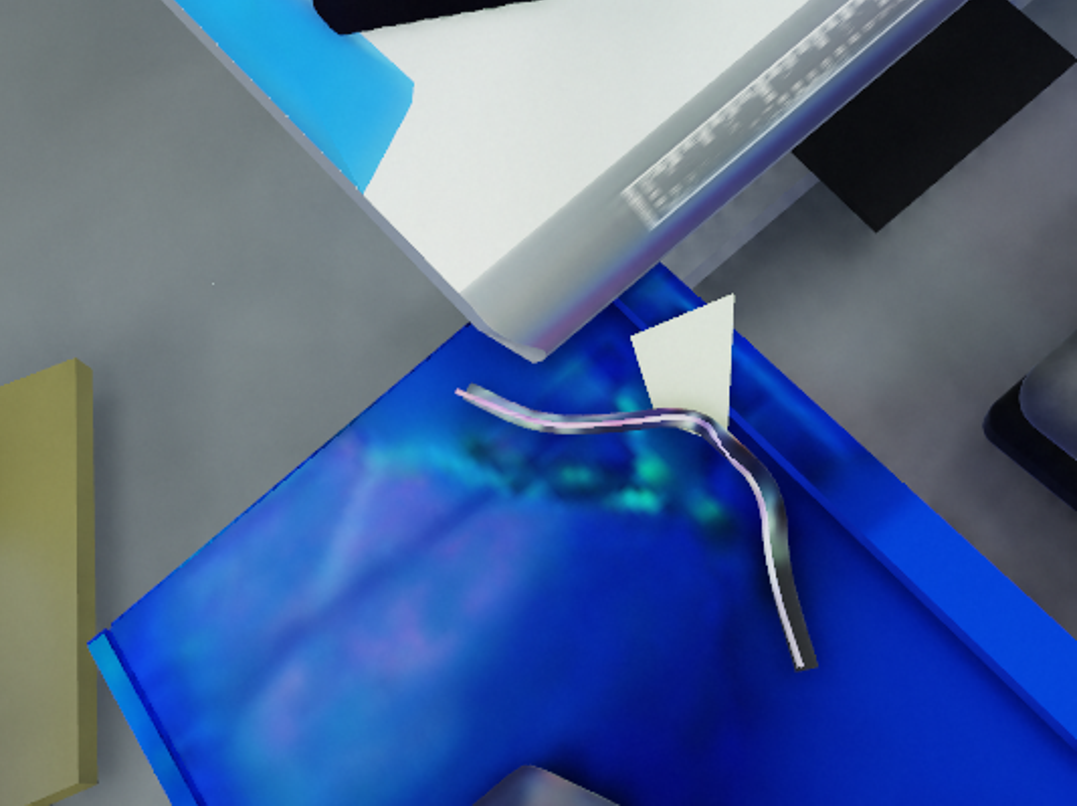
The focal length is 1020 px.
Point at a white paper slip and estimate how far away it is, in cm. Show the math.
Pixel: (698, 346)
Opposite edges: (636, 357), (731, 362)
Size in the image = √((731 - 636)² + (362 - 357)²) = 95 px
Physical size ≈ 4.6 cm
Distance from the camera = focal length · physical size / size in the image = 1020 · 4.6 / 95 = 49.4 cm
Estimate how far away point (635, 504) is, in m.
0.489
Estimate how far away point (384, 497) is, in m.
0.526
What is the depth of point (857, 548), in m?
0.454
